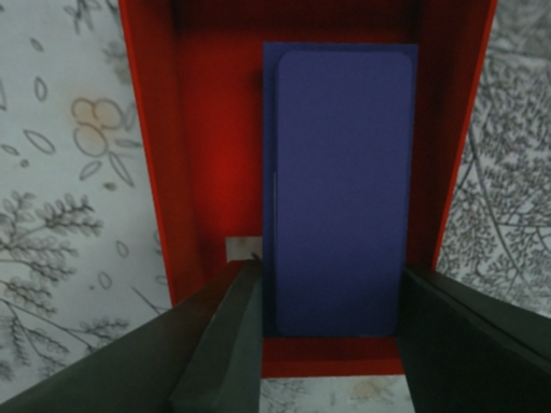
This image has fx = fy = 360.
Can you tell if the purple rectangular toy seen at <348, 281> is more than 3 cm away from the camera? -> Yes
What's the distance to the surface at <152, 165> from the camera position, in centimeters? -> About 7.1 cm
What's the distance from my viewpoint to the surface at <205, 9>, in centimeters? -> About 8.7 cm
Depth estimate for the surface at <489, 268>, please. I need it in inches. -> About 5.0 in
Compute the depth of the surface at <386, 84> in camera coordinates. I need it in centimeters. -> About 6.9 cm
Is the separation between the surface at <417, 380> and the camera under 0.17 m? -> Yes
